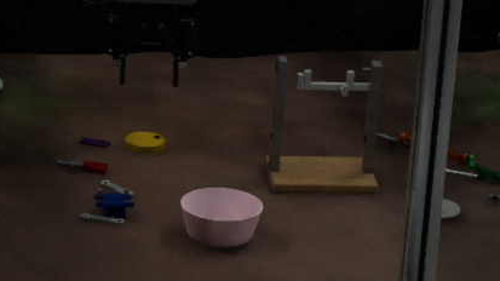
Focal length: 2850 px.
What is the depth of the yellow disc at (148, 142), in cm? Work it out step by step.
Actual span ≈ 6.2 cm
Edges: (124, 142), (164, 142)
Span in pixels = 164 - 124 = 40 px
Depth = focal length * actual span / span in pixels = 2850 * 6.2 / 40 = 441.8 cm
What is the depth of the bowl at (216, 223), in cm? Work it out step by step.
Actual span ≈ 10.8 cm
Edges: (184, 217), (259, 217)
Span in pixels = 259 - 184 = 75 px
Depth = focal length * actual span / span in pixels = 2850 * 10.8 / 75 = 410.4 cm
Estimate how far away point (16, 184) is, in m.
4.302
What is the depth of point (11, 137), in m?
4.472
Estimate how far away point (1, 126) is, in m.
4.511
